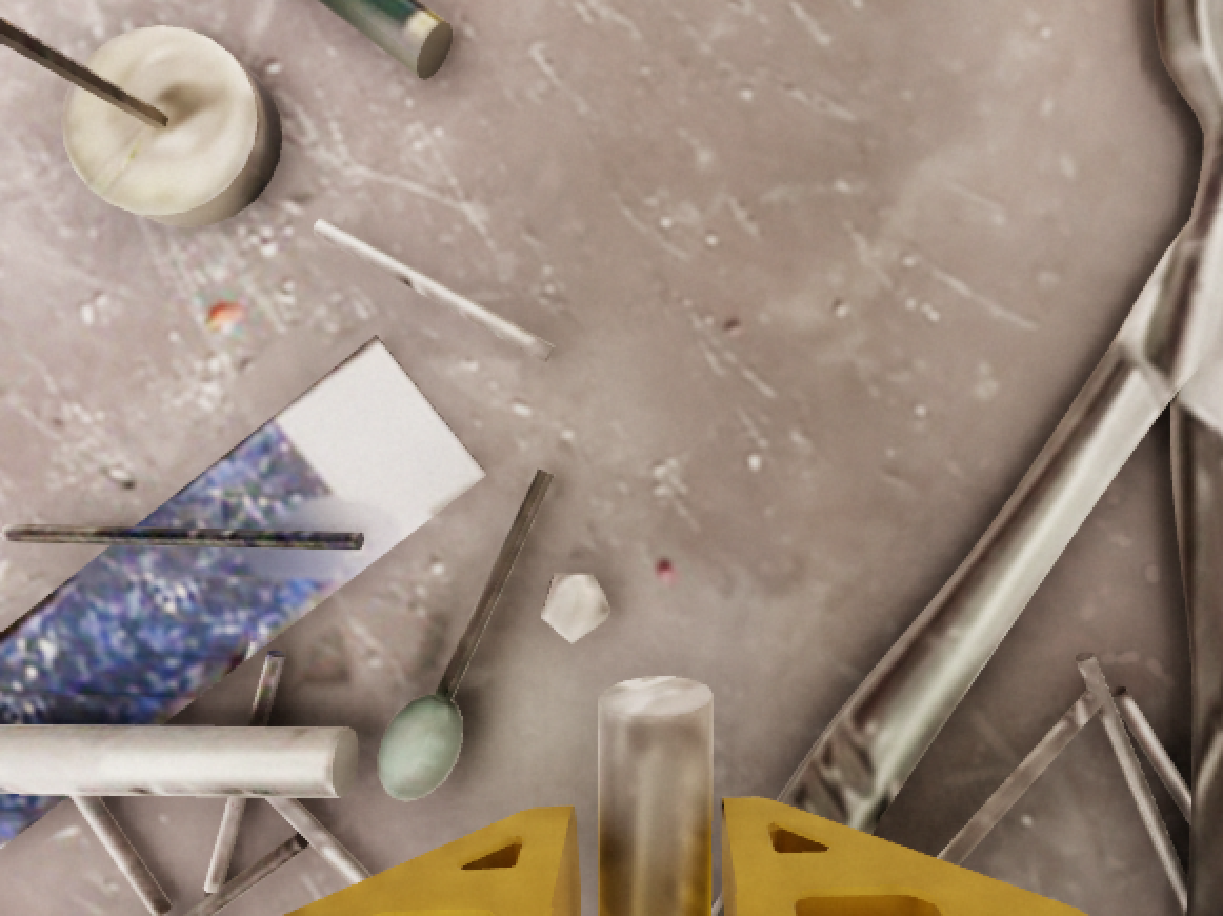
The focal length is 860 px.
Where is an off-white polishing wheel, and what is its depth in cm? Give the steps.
Pixel: (127, 137)
Edges: (134, 212), (143, 27)
Size in pixels = sqrt((143 - 134)^2 + (212 - 27)^2) = 185 px
Physical size ≈ 2.2 cm
Depth = focal length * physical size / size in pixels = 860 * 2.2 / 185 = 10.2 cm
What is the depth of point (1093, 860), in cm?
11.3
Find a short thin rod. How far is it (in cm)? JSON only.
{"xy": [228, 843], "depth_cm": 11.1}
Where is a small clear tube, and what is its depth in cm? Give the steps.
Pixel: (651, 738)
Edges: (598, 795), (711, 795)
Size in pixels = 711 - 598 = 113 px
Physical size ≈ 1.1 cm
Depth = focal length * physical size / size in pixels = 860 * 1.1 / 113 = 8.4 cm
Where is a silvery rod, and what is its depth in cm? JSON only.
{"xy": [253, 759], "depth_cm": 10.3}
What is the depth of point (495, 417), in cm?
11.2
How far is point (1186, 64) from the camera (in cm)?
10.2
